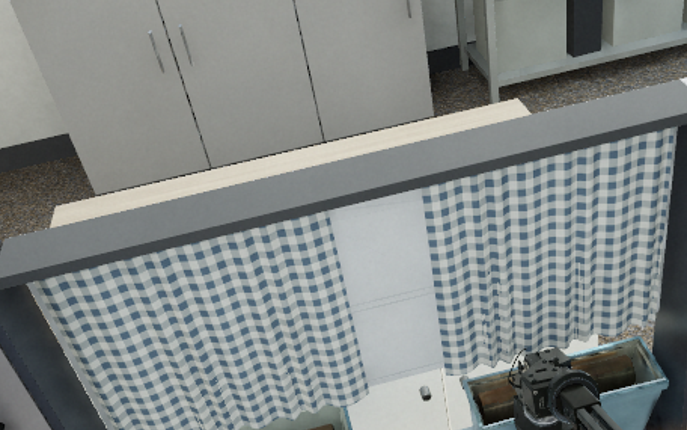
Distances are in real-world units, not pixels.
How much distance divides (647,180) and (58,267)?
57.2 cm

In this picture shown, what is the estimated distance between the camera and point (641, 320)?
875 millimetres

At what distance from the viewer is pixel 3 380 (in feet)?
2.23

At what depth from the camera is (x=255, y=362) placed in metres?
0.81

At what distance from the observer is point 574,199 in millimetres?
767

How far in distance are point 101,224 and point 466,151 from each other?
13.16 inches

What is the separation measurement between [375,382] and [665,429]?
39.3cm

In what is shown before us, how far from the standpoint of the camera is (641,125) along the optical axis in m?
0.67

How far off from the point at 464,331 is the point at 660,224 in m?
0.24

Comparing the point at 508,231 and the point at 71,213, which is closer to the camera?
the point at 508,231

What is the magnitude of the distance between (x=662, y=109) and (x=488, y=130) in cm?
15.8

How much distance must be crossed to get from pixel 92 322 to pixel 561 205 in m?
0.48

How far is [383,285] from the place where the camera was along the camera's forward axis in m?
0.79

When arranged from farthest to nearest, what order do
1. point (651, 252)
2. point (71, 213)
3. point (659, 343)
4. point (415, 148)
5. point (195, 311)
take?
1. point (71, 213)
2. point (659, 343)
3. point (651, 252)
4. point (195, 311)
5. point (415, 148)

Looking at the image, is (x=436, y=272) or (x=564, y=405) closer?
(x=564, y=405)

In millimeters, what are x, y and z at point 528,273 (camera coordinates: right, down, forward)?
(199, 63, 803)

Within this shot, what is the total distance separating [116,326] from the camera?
749mm

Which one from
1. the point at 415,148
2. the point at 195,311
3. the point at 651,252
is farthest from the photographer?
the point at 651,252

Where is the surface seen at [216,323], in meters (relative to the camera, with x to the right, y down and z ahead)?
(-0.129, 0.110, 0.768)

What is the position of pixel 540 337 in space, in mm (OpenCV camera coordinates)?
(229, 142, 866)

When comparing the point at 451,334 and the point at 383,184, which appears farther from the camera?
the point at 451,334

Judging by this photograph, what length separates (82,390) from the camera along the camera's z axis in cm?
79.8

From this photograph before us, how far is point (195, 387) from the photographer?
81.2cm
